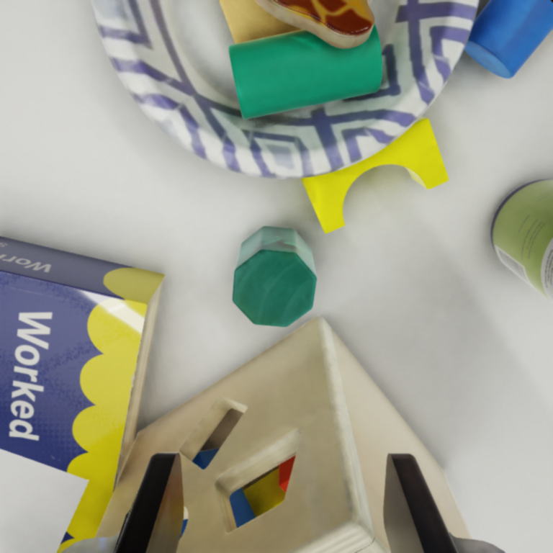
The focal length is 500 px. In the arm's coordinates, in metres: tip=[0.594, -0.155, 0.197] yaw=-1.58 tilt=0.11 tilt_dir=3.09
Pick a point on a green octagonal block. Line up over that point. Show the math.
Green octagonal block: pixel (276, 265)
Spot straight below the gripper: (280, 306)
Gap right in the picture: about -0.002 m
Gap up in the picture: about 0.020 m
Picture right, in the arm's axes = (cos(yaw), sin(yaw)) = (cos(-1.58), sin(-1.58)) = (-0.009, -1.000)
Picture up, in the arm's axes = (-sin(yaw), cos(yaw)) = (1.000, -0.009)
Move = gap right * picture right + gap up * picture up = -0.002 * (-0.009, -1.000) + 0.020 * (1.000, -0.009) = (0.020, 0.002) m
Target = tip + move = (0.594, -0.155) + (0.020, 0.002) = (0.614, -0.153) m
Length of the move = sqrt(0.020^2 + 0.002^2) = 0.02010 m
Lined up before moving (within 0.02 m)? 0.02010 >= 0.02, so no
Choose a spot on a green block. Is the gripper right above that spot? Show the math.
Green block: pixel (265, 91)
Spot straight below the gripper: (280, 306)
Gap right in the picture: about -0.007 m
Gap up in the picture: about 0.094 m
Picture right, in the arm's axes = (cos(yaw), sin(yaw)) = (cos(-1.58), sin(-1.58)) = (-0.009, -1.000)
Picture up, in the arm's axes = (-sin(yaw), cos(yaw)) = (1.000, -0.009)
Move = gap right * picture right + gap up * picture up = -0.007 * (-0.009, -1.000) + 0.094 * (1.000, -0.009) = (0.094, 0.006) m
Target = tip + move = (0.594, -0.155) + (0.094, 0.006) = (0.688, -0.149) m
Length of the move = sqrt(0.094^2 + 0.006^2) = 0.094 m
Lined up (within 0.02 m)? 0.094 >= 0.02, so no
